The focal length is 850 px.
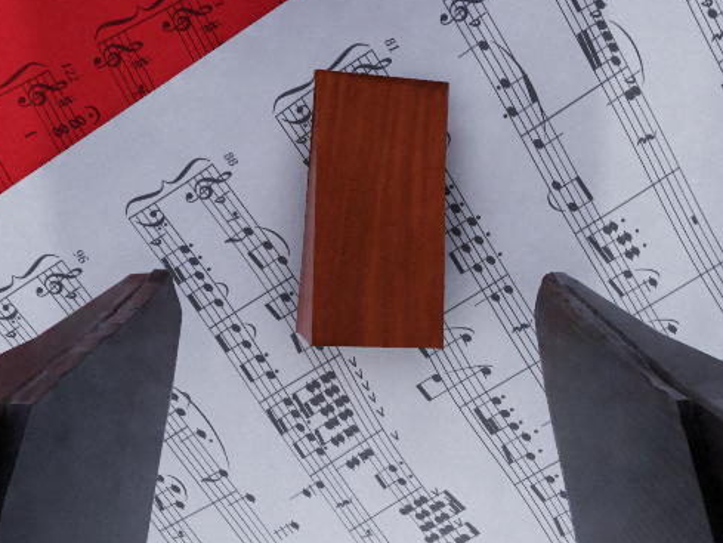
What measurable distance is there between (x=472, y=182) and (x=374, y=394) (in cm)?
5.5

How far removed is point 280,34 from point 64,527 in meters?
0.119

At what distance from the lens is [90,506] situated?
0.108 meters

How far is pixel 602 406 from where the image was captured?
0.382ft

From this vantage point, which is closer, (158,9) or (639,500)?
(639,500)

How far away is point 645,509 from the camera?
10.2 centimetres

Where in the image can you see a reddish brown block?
[357, 225]

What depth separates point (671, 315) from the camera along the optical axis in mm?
200

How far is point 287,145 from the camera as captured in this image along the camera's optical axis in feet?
0.624

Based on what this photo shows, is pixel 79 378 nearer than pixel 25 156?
Yes

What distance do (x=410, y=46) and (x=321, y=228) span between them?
0.044 m

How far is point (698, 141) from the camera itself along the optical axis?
19.1 centimetres

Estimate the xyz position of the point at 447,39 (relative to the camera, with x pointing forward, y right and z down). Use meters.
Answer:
(0.185, 0.019, -0.050)

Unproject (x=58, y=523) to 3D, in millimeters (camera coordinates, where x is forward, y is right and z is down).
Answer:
(97, -35, 29)

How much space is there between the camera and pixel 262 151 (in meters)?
0.190

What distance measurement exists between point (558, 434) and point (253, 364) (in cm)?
8.4

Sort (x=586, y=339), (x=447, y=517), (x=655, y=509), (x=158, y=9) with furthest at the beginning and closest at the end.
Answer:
(x=447, y=517), (x=158, y=9), (x=586, y=339), (x=655, y=509)

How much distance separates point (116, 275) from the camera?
19.6 cm
